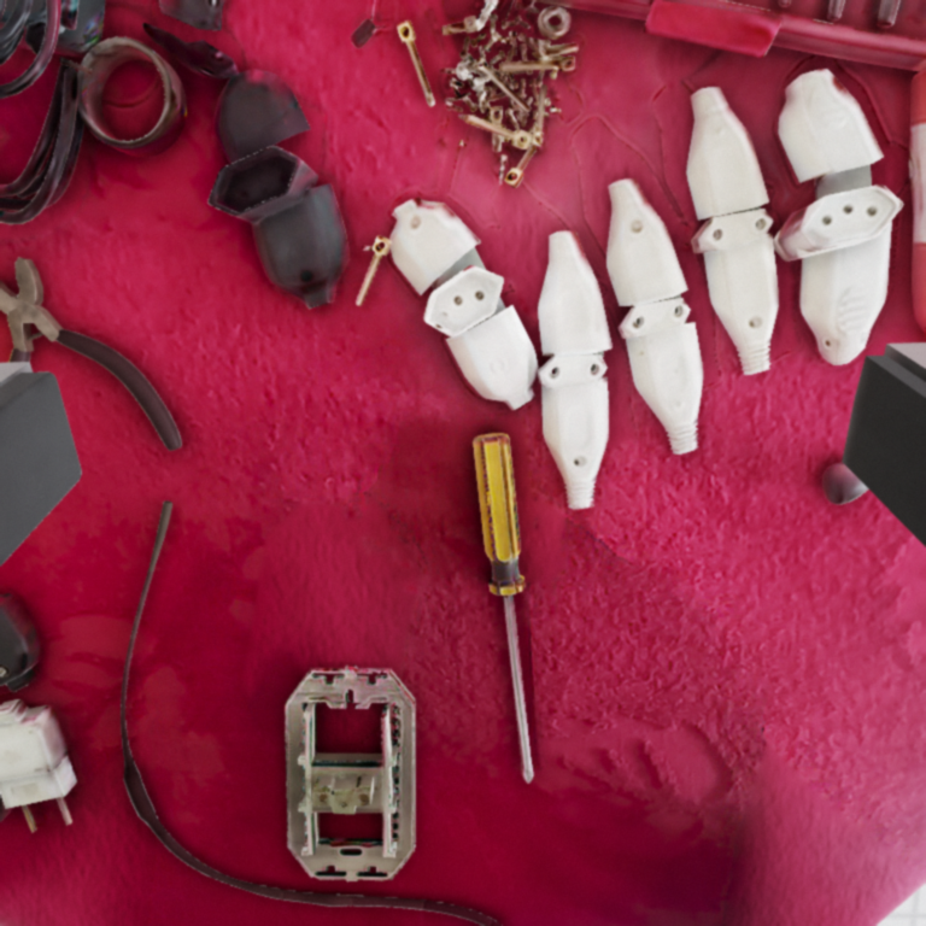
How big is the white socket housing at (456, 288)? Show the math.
Physical span ≈ 10.5 cm
Endpoints: (404, 202), (526, 402)
Apparent span = √((526 - 404)² + (402 - 202)²) = 234 px
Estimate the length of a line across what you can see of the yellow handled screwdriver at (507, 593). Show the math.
Physical span ≈ 17.8 cm
Endpoints: (490, 434), (528, 783)
Apparent span = √((528 - 490)² + (783 - 434)²) = 351 px
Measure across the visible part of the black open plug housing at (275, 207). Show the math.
Physical span ≈ 10.3 cm
Endpoints: (228, 79), (312, 307)
Apparent span = √((312 - 228)² + (307 - 79)²) = 243 px
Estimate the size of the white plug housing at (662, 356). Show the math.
Physical span ≈ 12.7 cm
Endpoints: (624, 179), (684, 453)
Apparent span = √((684 - 624)² + (453 - 179)²) = 280 px
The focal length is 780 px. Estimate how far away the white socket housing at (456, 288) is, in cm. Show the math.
Depth = focal length · physical span / apparent span = 780 · 10.5 / 234 = 35.0 cm
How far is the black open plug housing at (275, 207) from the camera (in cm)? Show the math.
Depth = focal length · physical span / apparent span = 780 · 10.3 / 243 = 33.1 cm
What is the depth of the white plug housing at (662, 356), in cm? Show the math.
Depth = focal length · physical span / apparent span = 780 · 12.7 / 280 = 35.4 cm
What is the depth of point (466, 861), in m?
0.41
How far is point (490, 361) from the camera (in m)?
0.35
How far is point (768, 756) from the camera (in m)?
0.40
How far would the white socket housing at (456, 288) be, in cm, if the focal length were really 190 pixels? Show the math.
Depth = focal length · physical span / apparent span = 190 · 10.5 / 234 = 8.5 cm
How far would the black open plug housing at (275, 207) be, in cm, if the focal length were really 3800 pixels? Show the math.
Depth = focal length · physical span / apparent span = 3800 · 10.3 / 243 = 161.1 cm
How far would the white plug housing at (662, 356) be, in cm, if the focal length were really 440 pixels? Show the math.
Depth = focal length · physical span / apparent span = 440 · 12.7 / 280 = 20.0 cm
